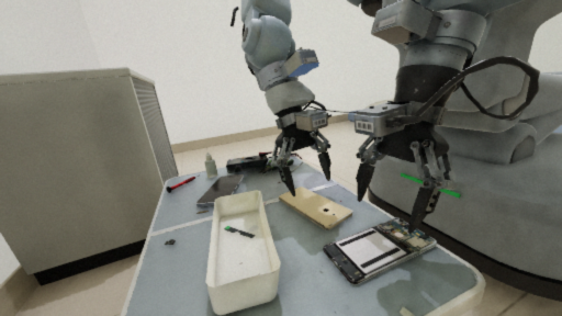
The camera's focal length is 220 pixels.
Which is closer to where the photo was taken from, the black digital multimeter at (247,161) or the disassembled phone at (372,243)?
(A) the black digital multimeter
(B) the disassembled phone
B
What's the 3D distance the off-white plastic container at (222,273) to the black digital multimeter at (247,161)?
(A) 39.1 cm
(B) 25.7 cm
A
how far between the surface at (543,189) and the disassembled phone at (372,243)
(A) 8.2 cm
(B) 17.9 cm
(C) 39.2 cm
C
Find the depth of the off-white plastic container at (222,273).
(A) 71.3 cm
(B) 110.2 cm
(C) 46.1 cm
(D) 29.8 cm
D
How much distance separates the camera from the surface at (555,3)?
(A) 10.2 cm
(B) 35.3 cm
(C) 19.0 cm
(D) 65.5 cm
B
